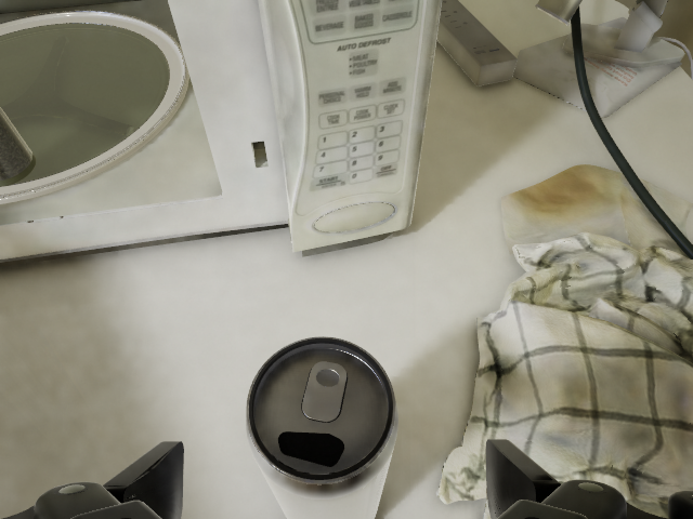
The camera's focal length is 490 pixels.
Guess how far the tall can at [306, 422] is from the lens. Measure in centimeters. 17.5 centimeters
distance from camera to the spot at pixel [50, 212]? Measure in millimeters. 368 millimeters
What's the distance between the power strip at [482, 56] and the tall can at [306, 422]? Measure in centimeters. 49.3 centimeters
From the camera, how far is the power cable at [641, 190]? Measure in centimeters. 42.3 centimeters
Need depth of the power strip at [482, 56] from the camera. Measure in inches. 21.3 inches
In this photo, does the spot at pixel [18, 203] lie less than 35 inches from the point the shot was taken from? yes
